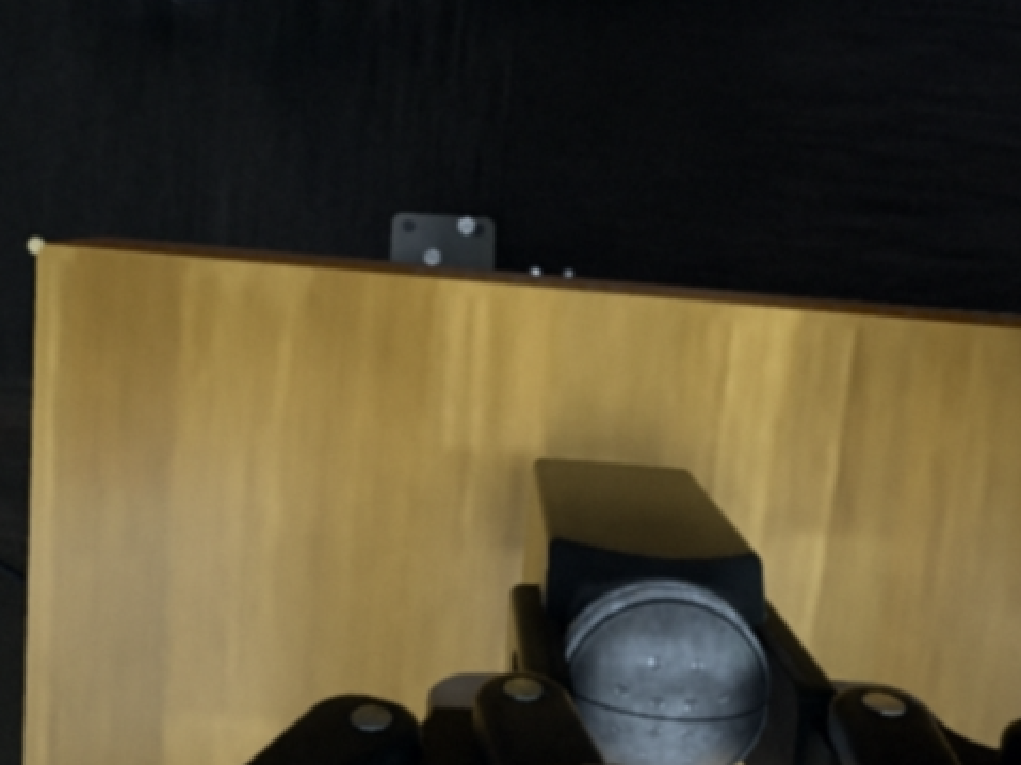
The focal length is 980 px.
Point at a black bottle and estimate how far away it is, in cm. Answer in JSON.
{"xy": [617, 604], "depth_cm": 13.8}
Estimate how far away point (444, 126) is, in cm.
91.5
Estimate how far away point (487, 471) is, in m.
0.217
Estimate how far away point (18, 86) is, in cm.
90.4
